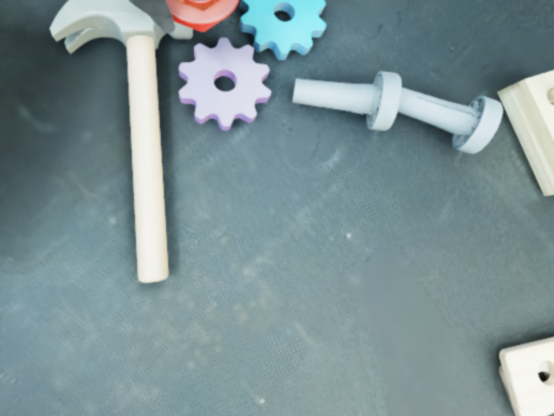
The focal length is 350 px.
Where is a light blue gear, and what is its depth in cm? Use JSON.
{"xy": [257, 1], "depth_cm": 21.3}
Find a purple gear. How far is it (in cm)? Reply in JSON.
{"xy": [241, 105], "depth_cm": 19.9}
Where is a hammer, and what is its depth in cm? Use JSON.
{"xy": [80, 15], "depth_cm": 18.1}
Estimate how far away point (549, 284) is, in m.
0.209
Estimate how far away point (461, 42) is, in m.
0.234
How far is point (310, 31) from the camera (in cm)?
21.3
